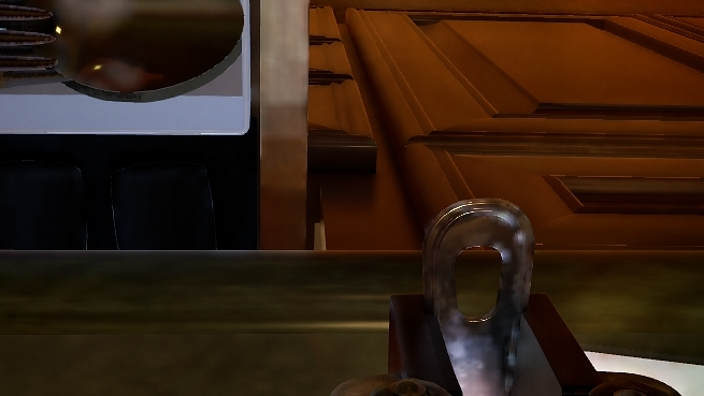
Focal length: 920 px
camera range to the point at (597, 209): 36.3 centimeters
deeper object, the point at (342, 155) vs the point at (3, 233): The point at (342, 155)
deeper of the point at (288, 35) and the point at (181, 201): The point at (181, 201)
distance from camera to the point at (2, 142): 39.2 centimeters
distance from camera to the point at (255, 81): 39.6 centimeters
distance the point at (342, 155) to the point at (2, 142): 16.1 centimeters
